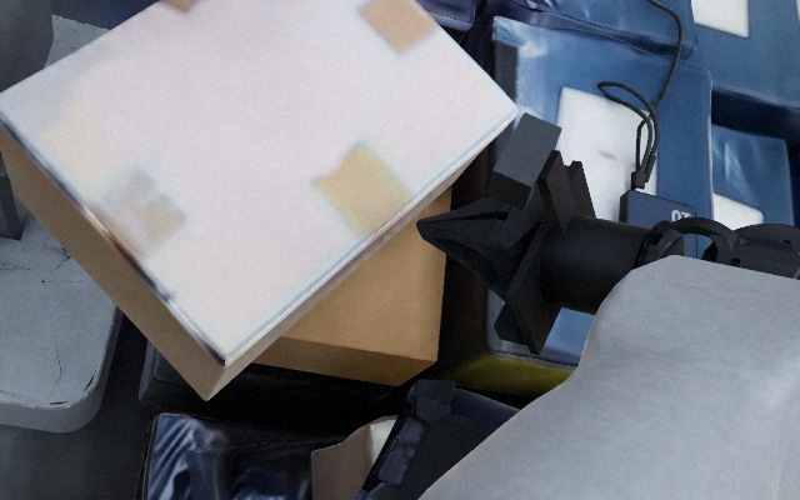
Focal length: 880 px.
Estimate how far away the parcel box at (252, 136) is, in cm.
62.0
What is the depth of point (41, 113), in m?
0.572
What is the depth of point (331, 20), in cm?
66.5
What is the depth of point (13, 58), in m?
0.724
